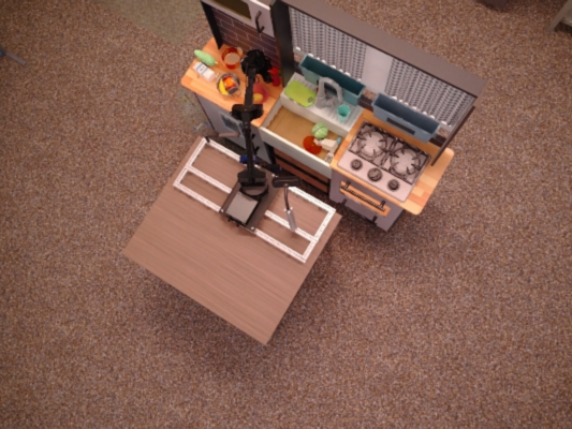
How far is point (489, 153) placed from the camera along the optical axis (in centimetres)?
235.7

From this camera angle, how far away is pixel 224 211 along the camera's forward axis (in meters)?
1.800

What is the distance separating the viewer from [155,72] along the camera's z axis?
2.587 metres

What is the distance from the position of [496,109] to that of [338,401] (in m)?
1.607

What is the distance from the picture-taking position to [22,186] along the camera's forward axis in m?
2.503

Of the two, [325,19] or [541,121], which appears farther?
[541,121]

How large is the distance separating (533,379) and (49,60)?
2941 mm

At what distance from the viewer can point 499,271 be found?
2236mm

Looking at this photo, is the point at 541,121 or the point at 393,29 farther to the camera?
the point at 393,29

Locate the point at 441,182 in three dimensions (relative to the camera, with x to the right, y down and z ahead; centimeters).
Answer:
(75.7, -15.4, 234.4)

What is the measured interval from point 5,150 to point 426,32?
2334mm

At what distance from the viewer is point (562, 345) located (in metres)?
2.149

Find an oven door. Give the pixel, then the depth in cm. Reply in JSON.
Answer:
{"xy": [361, 197], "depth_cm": 187.2}

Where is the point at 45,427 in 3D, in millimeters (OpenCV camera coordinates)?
(-1137, 1007, 2233)

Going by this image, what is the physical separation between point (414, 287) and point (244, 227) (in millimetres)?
921

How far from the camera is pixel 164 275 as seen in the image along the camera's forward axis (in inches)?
71.05

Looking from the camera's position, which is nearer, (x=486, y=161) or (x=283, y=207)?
(x=283, y=207)

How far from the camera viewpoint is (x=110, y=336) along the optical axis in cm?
230.2

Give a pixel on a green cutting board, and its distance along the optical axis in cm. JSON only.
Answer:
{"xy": [294, 90], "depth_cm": 191.6}
